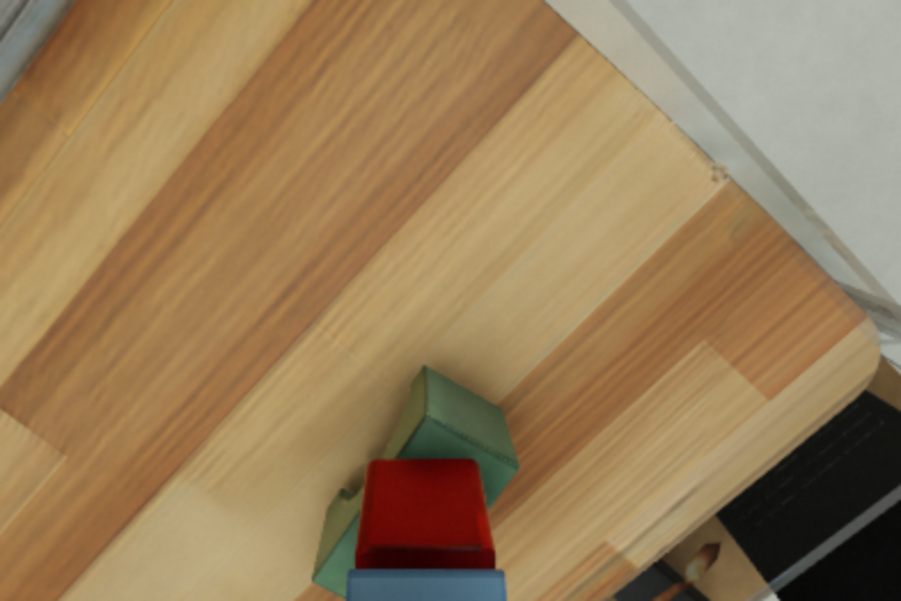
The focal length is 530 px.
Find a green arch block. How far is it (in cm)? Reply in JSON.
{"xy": [466, 420], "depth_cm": 14.4}
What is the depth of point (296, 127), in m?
0.149
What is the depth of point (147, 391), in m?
0.167
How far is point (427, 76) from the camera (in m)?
0.146
